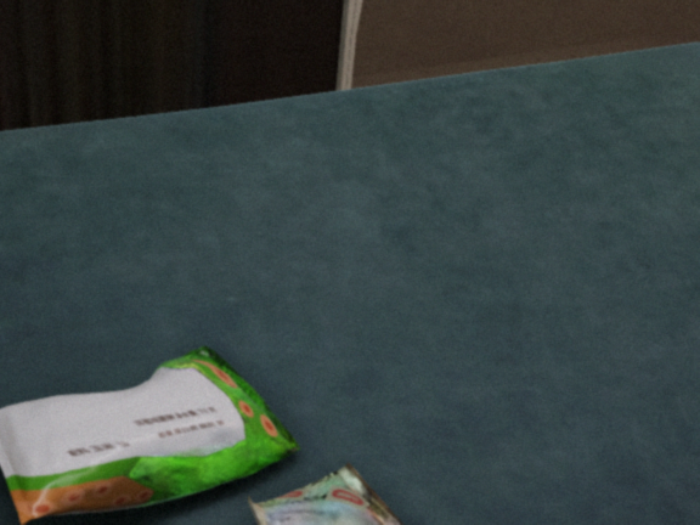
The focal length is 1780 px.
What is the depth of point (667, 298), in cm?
120.0
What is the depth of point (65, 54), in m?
1.66
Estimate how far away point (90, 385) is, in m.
1.13
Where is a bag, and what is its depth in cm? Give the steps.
Position in the image: (97, 455)
Edge pixels: (123, 390), (158, 502)
Size in pixels = √((158 − 123)² + (502 − 390)²) = 117 px
Actual size ≈ 7.0 cm
Depth = focal length × actual size / size in pixels = 1780 × 7.0 / 117 = 106.5 cm
